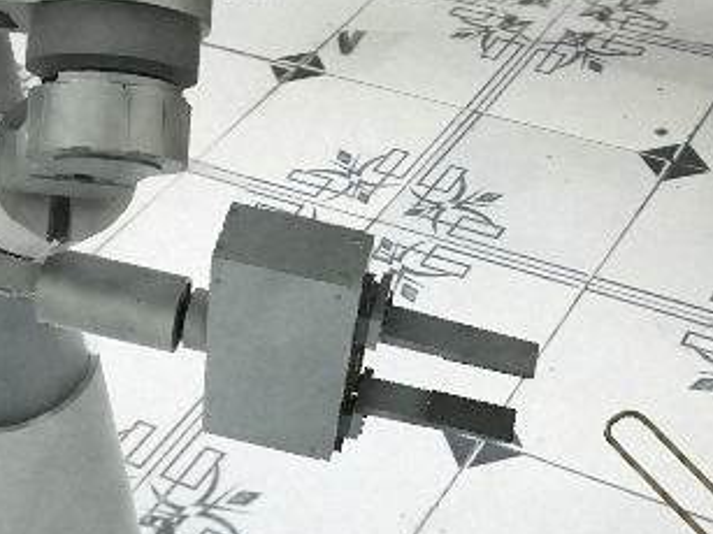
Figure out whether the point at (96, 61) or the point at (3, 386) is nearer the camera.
The point at (96, 61)
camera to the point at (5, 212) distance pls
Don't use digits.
Six hundred fifty-nine millimetres
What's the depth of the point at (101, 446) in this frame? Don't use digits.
One thousand two hundred thirty-three millimetres
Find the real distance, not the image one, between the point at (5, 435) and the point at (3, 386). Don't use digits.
Forty-five millimetres
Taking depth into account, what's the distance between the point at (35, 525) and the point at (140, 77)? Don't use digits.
Seven hundred sixty-one millimetres
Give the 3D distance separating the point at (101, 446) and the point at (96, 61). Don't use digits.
Seven hundred twenty-four millimetres
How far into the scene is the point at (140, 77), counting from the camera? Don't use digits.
Five hundred fifty-two millimetres
